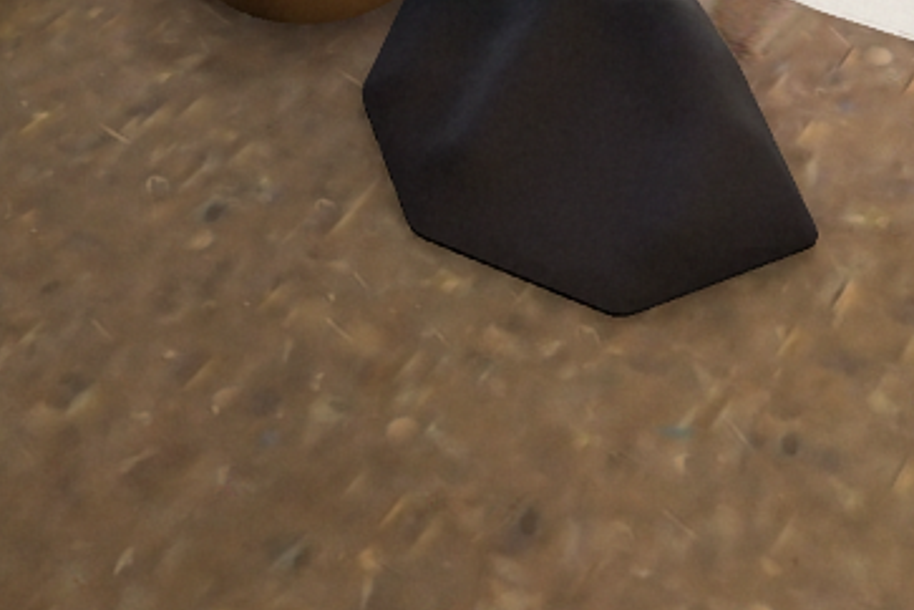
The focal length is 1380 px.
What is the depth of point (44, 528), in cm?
36.5
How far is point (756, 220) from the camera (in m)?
0.428
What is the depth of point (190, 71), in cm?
47.2
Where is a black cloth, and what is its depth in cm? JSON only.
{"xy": [618, 165], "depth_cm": 44.1}
